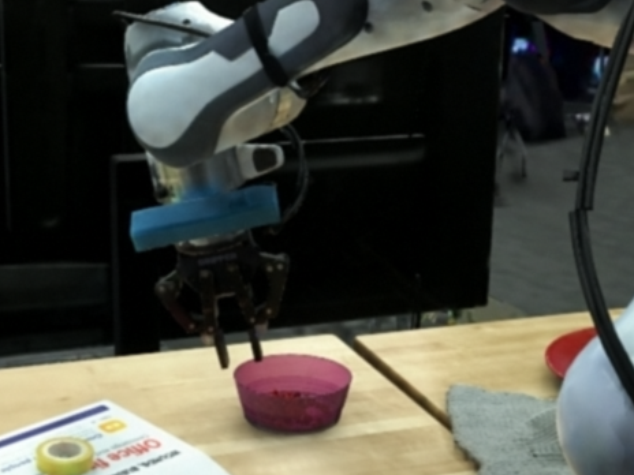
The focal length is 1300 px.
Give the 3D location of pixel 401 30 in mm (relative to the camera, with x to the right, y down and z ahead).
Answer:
(63, -157, 997)

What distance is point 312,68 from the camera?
1.02 m

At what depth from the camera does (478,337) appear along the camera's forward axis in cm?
155.9

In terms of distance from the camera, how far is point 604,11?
831 mm

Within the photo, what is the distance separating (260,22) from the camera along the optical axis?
1014 mm

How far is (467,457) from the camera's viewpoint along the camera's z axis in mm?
1233

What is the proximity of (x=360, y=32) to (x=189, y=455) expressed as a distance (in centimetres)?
36.4

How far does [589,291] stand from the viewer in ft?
2.33

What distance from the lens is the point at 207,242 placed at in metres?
1.23

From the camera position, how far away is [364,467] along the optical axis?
1206 millimetres

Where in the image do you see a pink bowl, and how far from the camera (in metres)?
[291,418], 1.256 metres

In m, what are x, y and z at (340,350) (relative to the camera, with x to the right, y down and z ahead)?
(0.027, 0.130, 1.506)
